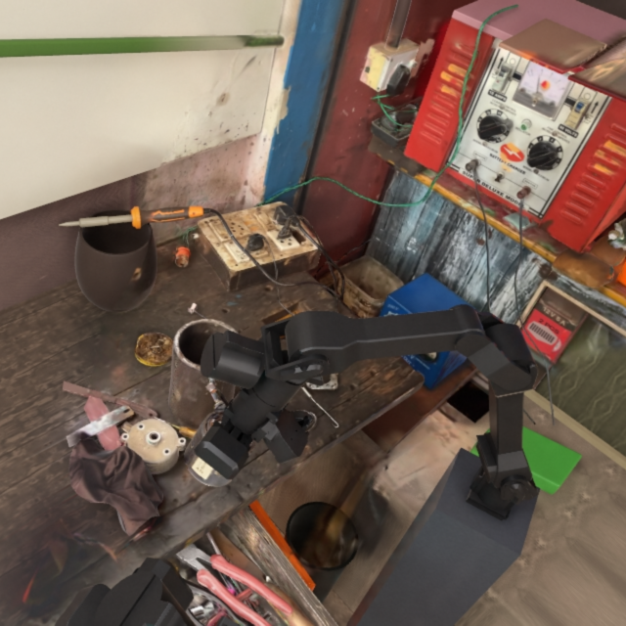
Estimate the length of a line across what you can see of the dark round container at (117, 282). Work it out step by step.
Real size ≈ 15.0 cm
Edges: (75, 267), (157, 267)
Apparent size = 157 - 75 = 82 px
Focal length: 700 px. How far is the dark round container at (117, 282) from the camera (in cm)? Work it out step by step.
Depth = focal length * real size / apparent size = 700 * 15.0 / 82 = 128.0 cm
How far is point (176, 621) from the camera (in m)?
0.49
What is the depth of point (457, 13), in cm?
133.8
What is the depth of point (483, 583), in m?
1.17
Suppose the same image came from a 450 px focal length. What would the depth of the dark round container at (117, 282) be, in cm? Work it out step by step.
Depth = focal length * real size / apparent size = 450 * 15.0 / 82 = 82.3 cm
